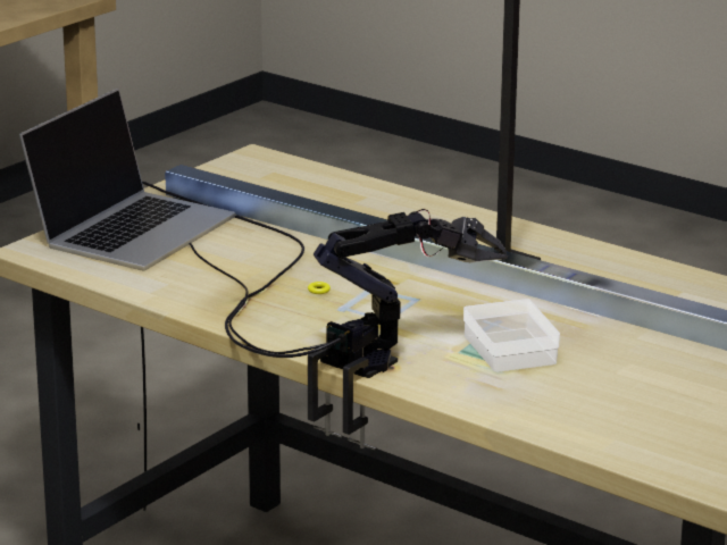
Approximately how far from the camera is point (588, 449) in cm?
313.9

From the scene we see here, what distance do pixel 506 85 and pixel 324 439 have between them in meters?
1.043

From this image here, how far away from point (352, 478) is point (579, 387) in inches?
56.59

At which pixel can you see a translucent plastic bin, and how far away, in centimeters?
(492,333), 350.6 centimeters

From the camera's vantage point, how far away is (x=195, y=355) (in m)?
5.261

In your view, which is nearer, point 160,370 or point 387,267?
point 387,267

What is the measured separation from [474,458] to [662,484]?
175.1 centimetres

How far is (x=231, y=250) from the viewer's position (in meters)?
3.832

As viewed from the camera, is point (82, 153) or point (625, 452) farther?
point (82, 153)

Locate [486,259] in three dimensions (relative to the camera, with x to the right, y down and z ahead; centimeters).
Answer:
(19.9, -2.1, 338.5)

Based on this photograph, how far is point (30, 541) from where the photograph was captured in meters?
4.431

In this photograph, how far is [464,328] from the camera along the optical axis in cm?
352.7

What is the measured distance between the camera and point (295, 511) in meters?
4.552

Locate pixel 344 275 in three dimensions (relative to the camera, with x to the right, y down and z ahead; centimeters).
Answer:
(-3.0, 0.4, 331.9)

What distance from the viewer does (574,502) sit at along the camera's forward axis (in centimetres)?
459.6

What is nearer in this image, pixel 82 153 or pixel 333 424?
pixel 82 153

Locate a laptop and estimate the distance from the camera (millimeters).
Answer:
(74, 193), 3890 millimeters

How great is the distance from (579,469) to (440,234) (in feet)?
1.511

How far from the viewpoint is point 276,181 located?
4.157 m
